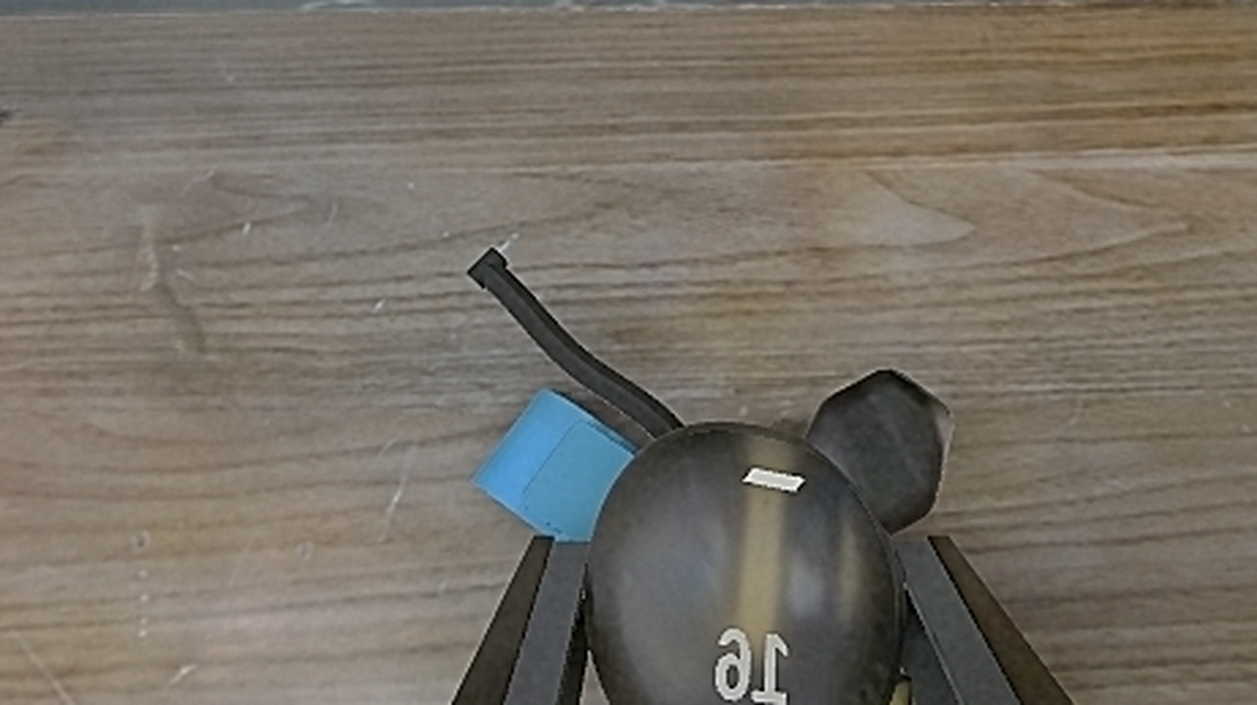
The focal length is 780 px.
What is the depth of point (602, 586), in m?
0.14
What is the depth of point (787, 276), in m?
0.25
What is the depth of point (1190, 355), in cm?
24.1
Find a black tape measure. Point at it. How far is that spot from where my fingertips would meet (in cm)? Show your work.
Where the fingertips would meet: pixel (738, 565), depth ≈ 16.5 cm
Black tape measure: pixel (752, 676), depth ≈ 13.3 cm
Ahead = object depth − fingertip depth = 13.3 − 16.5 = -3.2 cm
Right of the fingertips ≈ 0.0 cm
Down from the fingertips ≈ 0.9 cm
Straight-line distance = √(ahead² + right² + down²) = √((-3.2)² + 0.0² + 0.9²) = 3.3 cm
